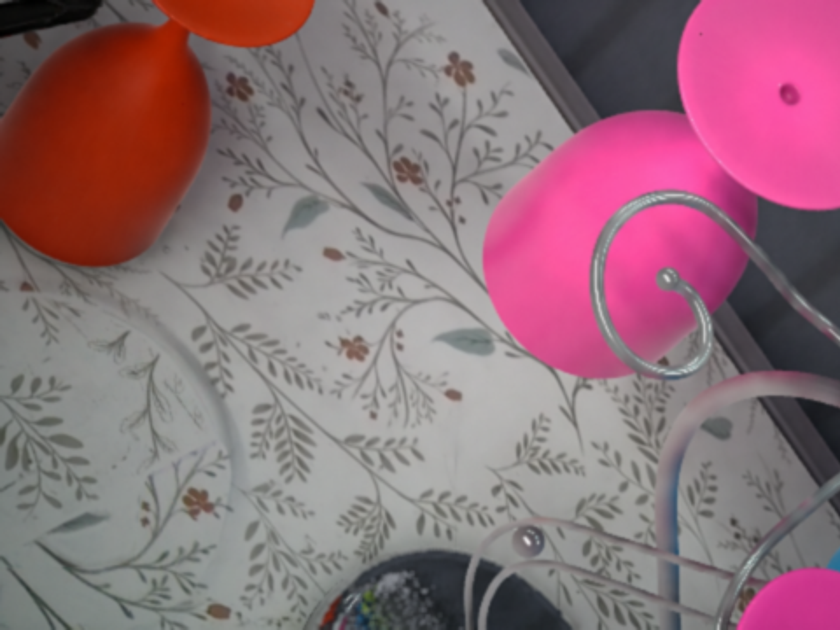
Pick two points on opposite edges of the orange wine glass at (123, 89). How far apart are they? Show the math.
Actual span ≈ 7.1 cm
Endpoints: (59, 46), (207, 147)
Span in pixels = √((207 − 59)² + (147 − 46)²) = 179 px
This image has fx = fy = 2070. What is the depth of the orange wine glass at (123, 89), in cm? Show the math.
Depth = focal length × actual span ÷ span in pixels = 2070 × 7.1 ÷ 179 = 82.1 cm
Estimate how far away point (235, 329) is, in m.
0.90
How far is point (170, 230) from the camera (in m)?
0.91
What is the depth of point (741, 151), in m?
0.59
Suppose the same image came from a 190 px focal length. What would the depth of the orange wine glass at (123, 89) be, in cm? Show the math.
Depth = focal length × actual span ÷ span in pixels = 190 × 7.1 ÷ 179 = 7.5 cm
